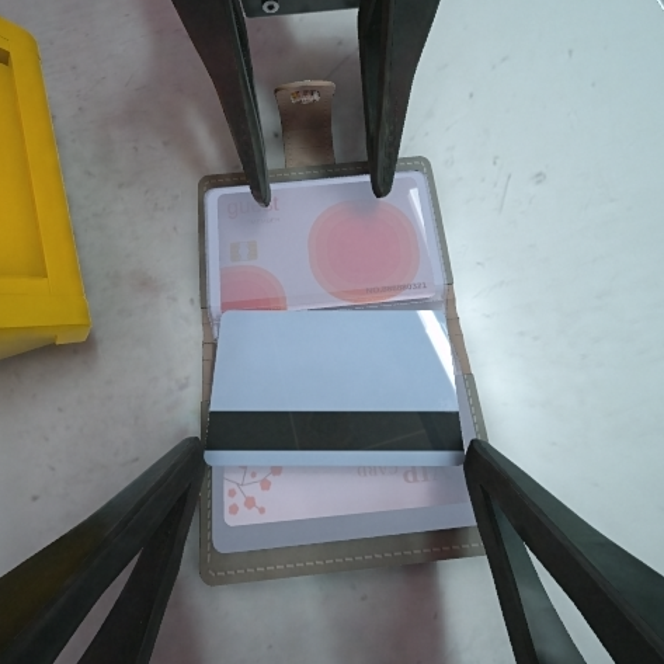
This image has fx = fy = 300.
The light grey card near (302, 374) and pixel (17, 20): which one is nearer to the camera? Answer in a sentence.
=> Between the light grey card near (302, 374) and pixel (17, 20), the one that comes first in depth is the light grey card near (302, 374).
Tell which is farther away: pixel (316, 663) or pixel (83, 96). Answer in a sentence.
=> Between pixel (316, 663) and pixel (83, 96), the more distant from the lens is pixel (83, 96).
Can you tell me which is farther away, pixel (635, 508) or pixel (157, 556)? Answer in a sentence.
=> In this photo, of pixel (635, 508) and pixel (157, 556), the more distant one is pixel (635, 508).
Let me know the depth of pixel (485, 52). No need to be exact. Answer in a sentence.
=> The image puts pixel (485, 52) at a depth of 0.15 m.
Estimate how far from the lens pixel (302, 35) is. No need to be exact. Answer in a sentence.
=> The distance between the lens and pixel (302, 35) is 0.15 m.
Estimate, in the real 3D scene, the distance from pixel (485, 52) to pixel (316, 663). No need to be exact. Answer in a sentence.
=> The vector from pixel (485, 52) to pixel (316, 663) has a length of 0.27 m.
